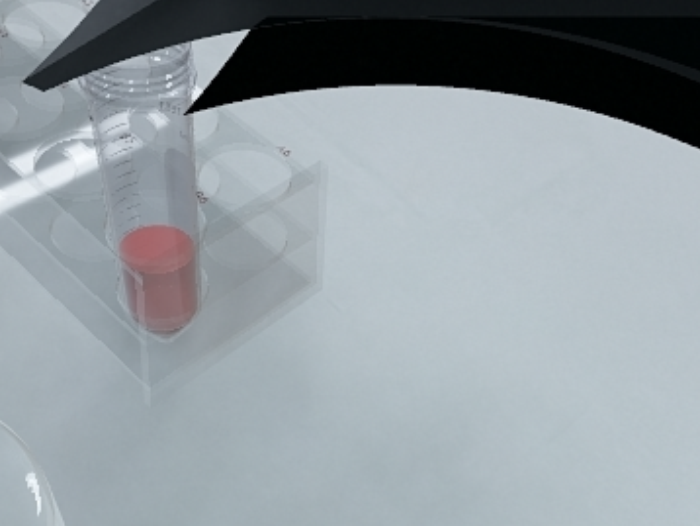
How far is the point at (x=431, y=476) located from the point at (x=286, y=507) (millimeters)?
52 mm

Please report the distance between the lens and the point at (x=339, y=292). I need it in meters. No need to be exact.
0.34 m

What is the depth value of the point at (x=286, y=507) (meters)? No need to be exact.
0.28 m

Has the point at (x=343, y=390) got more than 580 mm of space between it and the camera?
no

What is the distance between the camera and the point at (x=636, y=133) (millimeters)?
436 mm

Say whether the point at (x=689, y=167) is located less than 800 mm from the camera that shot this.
yes

